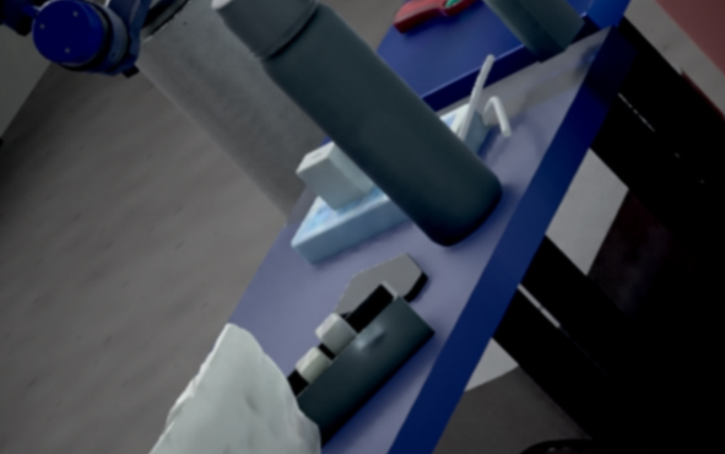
(1) How far from the camera would you say the dark water bottle lid at pixel column 250, row 10 is?
a. 89 cm b. 135 cm c. 203 cm d. 308 cm
Solution: d
(2) I'd like to know the distance between the spot at pixel column 416, row 125 and the dark water bottle lid at pixel column 250, row 10.
a. 72 cm b. 18 cm c. 46 cm d. 29 cm
Solution: b
(3) What distance is the large dark water bottle at pixel column 363, row 91 from the camera at?
a. 311 cm b. 146 cm c. 213 cm d. 100 cm
Solution: a
(4) Looking at this photo, is the spot at pixel column 416, row 125 farther from the camera than the spot at pixel column 547, row 400?
a. Yes b. No
Solution: b
